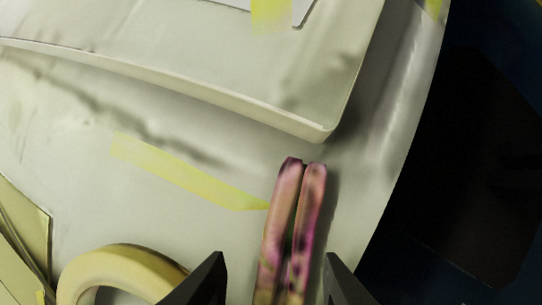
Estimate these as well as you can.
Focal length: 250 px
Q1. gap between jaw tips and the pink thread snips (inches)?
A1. about 0.5 inches

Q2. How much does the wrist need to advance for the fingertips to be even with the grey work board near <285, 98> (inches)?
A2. about 0.5 inches

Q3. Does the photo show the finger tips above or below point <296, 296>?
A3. above

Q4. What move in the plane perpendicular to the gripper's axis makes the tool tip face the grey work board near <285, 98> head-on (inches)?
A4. right: 0.2 inches and up: 2.2 inches

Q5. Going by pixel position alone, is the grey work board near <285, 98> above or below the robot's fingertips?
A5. above

